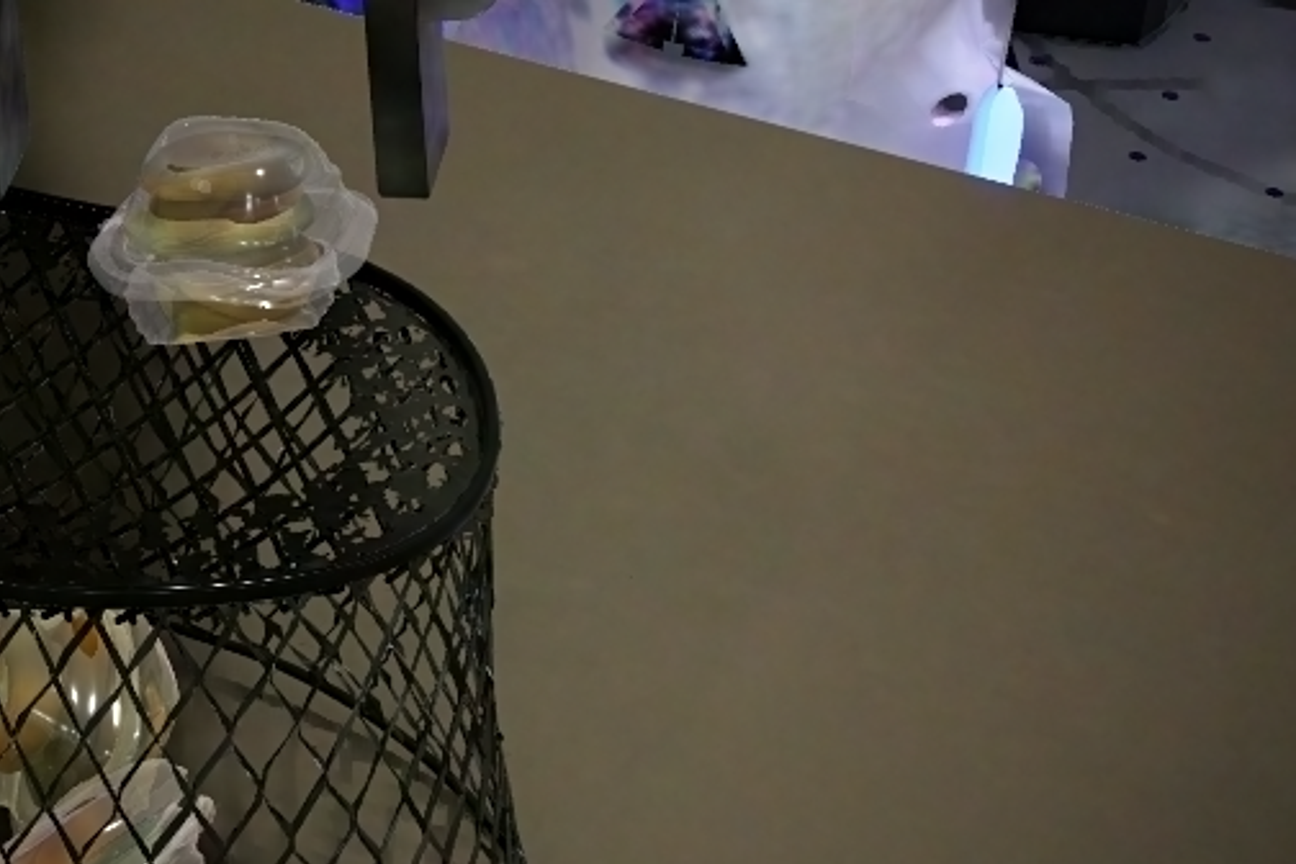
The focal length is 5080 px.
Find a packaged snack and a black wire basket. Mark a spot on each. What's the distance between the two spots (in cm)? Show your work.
Packaged snack: pixel (235, 222), depth ≈ 76.2 cm
Black wire basket: pixel (407, 551), depth ≈ 74.8 cm
Difference in the image plane ≈ 5.6 cm
Depth difference = 76.2 - 74.8 = 1.4 cm
Distance = √(difference in the image plane² + depth difference²) = √(5.6² + 1.4²) = 5.8 cm
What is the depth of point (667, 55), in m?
1.207
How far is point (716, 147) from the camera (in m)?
1.075
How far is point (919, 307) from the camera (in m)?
1.029
